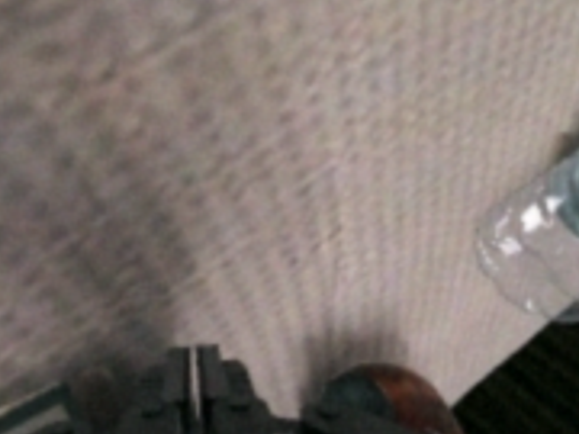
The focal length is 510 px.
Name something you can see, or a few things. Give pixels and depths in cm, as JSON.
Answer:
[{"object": "clear water bottle", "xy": [574, 233], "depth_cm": 23.4}]

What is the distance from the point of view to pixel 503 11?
19.5cm

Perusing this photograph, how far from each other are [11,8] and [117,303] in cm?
9.0

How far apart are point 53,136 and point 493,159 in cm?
20.7

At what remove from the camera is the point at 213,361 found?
0.447 feet

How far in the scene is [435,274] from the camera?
11.35 inches

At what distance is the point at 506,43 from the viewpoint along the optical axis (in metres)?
0.207

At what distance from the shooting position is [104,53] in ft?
0.346

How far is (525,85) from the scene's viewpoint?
23.5 cm

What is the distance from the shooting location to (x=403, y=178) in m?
0.214

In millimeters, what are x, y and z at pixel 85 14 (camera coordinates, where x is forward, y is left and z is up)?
(99, 44, 42)

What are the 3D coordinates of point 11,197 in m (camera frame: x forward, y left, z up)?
(0.109, 0.066, 0.005)

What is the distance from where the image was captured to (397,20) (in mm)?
161
